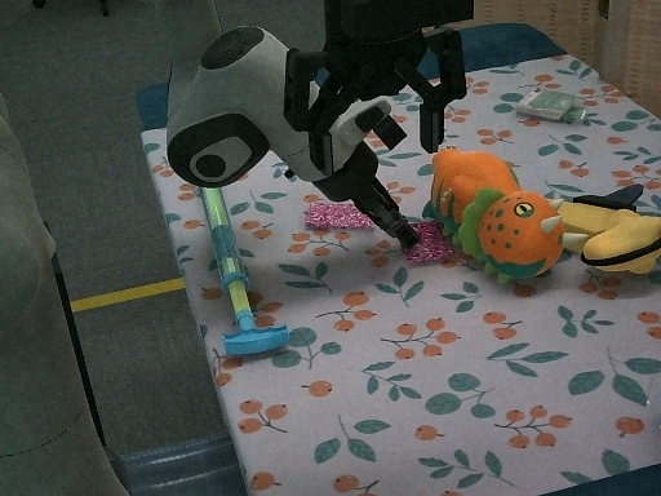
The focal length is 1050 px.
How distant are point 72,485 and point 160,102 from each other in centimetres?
96.7

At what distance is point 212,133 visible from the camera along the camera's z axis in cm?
108.1

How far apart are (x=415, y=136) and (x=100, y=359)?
114.0cm

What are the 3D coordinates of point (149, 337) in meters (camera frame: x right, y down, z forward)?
(-0.421, 0.208, 2.429)

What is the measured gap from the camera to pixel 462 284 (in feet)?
3.942

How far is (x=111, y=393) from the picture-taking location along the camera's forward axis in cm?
226.8

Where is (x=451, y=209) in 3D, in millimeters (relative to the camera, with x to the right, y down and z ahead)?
(142, -45, 1231)

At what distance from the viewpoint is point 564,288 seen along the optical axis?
1.180 meters

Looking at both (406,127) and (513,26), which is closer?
(406,127)

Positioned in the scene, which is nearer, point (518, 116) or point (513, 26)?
point (518, 116)

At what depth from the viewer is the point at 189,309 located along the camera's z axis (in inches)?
98.98

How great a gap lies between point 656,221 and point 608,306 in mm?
107

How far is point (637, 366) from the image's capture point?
1057mm

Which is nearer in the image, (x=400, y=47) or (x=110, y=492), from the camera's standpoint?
(x=400, y=47)

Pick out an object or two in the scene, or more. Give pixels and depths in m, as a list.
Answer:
- orange plush animal toy (486,193): 1.185 m
- pink patterned card (325,211): 1.354 m

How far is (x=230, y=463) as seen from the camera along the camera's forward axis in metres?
1.559

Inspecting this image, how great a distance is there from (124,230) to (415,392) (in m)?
1.927

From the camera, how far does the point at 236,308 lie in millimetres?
1156
